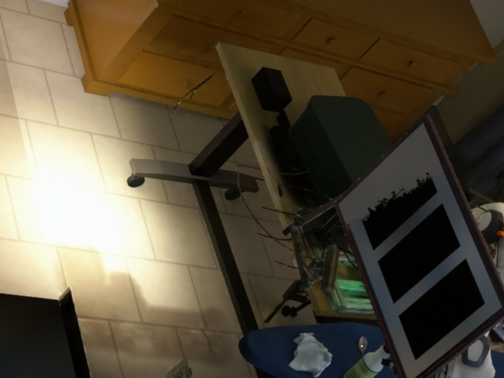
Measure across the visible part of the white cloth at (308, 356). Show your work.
Physical span: about 10.8 cm
Endpoints: (297, 346), (322, 370)
Span in the image = sqrt((322 - 297)^2 + (370 - 346)^2) = 35 px
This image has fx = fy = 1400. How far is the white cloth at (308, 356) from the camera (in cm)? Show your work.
Distance = focal length * physical span / span in the image = 1400 * 10.8 / 35 = 432.0 cm
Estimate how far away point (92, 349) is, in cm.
513.5
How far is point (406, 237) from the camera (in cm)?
383.6
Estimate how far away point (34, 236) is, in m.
5.303
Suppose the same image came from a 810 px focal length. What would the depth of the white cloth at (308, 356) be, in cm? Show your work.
Distance = focal length * physical span / span in the image = 810 * 10.8 / 35 = 249.9 cm
